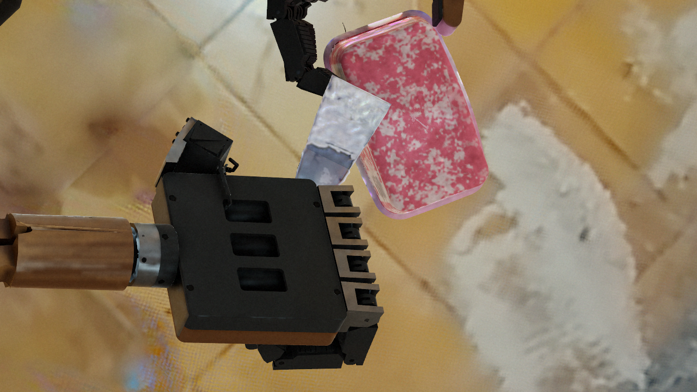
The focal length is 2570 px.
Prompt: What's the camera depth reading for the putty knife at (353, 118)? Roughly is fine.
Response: roughly 2.0 metres

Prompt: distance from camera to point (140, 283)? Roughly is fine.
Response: roughly 1.8 metres

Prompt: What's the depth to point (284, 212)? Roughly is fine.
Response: roughly 1.8 metres

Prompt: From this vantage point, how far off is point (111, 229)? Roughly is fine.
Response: roughly 1.8 metres

